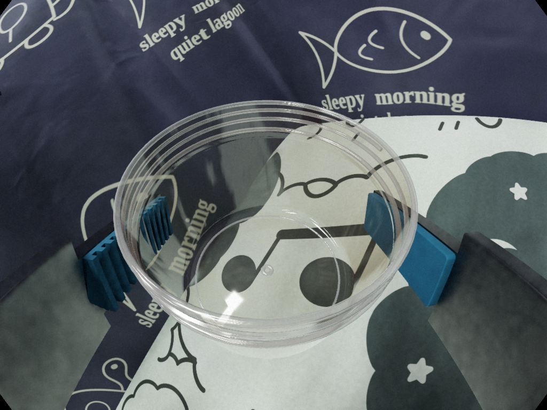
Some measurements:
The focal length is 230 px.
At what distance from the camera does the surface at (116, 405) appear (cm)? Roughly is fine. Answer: 25 cm.
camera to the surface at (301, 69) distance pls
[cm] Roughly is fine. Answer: 37 cm.
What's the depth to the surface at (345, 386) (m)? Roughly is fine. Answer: 0.15 m.
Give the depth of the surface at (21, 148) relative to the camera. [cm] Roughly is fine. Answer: 15 cm.
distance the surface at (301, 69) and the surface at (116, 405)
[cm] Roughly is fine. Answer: 75 cm.
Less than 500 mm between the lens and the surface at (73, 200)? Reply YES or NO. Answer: YES.
